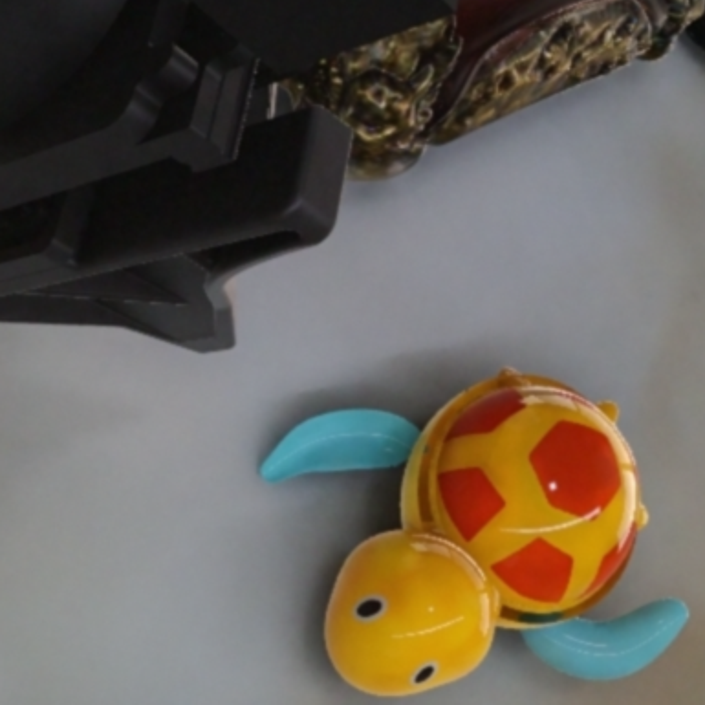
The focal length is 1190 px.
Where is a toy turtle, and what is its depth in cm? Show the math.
Pixel: (478, 550)
Opposite edges: (331, 594), (639, 487)
Apparent size = √((639 − 331)² + (594 − 487)²) = 326 px
Physical size ≈ 8.9 cm
Distance = focal length × physical size ÷ apparent size = 1190 × 8.9 ÷ 326 = 32.5 cm
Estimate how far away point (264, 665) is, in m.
0.323
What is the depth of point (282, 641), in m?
0.328
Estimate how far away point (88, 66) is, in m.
0.191
